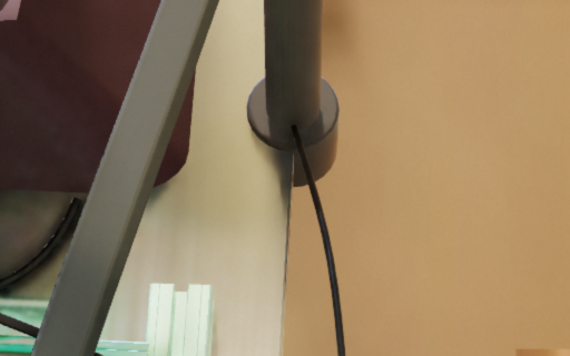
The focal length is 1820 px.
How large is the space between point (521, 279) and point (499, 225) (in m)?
0.07

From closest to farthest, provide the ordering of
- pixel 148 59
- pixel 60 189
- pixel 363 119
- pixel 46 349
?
pixel 46 349, pixel 148 59, pixel 60 189, pixel 363 119

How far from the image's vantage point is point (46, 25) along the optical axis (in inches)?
40.57

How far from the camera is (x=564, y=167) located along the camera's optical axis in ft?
6.55

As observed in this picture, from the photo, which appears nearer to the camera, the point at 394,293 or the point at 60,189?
the point at 60,189

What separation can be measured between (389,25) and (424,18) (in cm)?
4.2

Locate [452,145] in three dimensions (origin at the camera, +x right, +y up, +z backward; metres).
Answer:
(0.184, 0.036, -2.009)

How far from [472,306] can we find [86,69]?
3.060 ft

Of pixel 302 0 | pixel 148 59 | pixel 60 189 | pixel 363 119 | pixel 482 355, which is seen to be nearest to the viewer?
pixel 148 59

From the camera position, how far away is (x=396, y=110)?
6.653 ft

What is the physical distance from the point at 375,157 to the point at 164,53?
1284mm

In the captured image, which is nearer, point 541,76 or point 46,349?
point 46,349

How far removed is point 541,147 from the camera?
200.9 centimetres

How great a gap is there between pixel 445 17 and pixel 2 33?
114.0 cm

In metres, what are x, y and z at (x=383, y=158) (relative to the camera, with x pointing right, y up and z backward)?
(0.108, 0.021, -2.000)

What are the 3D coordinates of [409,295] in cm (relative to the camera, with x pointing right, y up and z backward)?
(13.1, -12.4, -192.5)

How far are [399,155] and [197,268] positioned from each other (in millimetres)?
898

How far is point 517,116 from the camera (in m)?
2.03

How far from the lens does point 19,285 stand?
1.12 metres

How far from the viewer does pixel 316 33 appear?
3.514 feet

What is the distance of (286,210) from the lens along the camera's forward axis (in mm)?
1144

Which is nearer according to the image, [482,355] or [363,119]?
[482,355]

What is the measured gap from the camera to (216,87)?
118.5 cm
